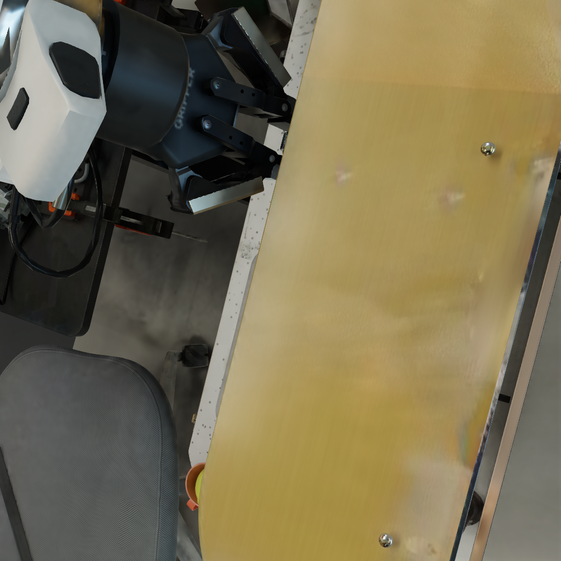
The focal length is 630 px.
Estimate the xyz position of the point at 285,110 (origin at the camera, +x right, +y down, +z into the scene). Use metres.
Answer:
(0.003, -0.113, 0.418)

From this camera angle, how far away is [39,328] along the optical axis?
1.685 metres

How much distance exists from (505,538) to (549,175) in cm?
110.1

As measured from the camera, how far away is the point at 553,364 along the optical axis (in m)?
1.214

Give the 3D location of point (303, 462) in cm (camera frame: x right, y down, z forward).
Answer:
(1.3, 10.5, 36.4)

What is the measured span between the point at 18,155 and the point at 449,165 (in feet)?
0.729

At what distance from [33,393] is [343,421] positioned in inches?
35.64

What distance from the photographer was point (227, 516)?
0.379 m

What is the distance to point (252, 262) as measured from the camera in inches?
33.37

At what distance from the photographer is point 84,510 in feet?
3.442

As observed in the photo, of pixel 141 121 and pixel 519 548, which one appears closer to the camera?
pixel 141 121

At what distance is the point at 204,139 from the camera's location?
1.293 ft

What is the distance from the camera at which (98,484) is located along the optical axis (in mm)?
1042

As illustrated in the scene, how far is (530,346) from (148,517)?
2.719 feet

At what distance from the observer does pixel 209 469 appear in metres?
0.385

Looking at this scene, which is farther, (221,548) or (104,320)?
(104,320)

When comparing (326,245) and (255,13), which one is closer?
(326,245)
